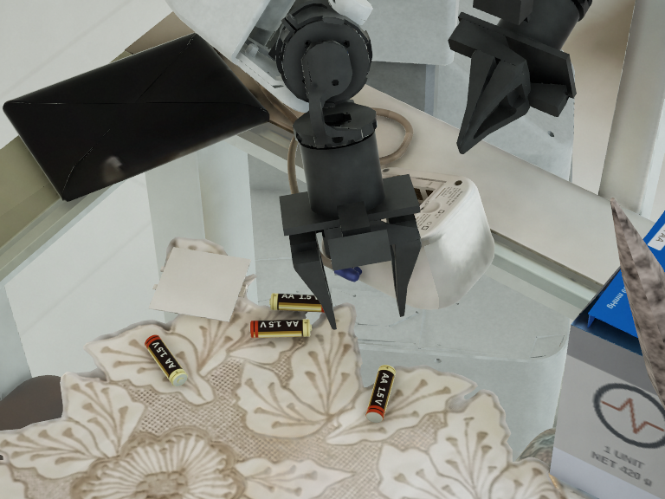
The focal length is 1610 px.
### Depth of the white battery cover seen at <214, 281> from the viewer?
1.36m

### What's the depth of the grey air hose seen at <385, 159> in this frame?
1.46m

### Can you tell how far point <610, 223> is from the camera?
1.41m

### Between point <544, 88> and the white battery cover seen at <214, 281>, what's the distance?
0.32m

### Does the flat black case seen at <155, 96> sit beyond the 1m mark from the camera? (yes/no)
yes

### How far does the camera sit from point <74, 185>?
1.43m

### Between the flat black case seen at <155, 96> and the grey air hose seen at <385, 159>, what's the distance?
0.23m

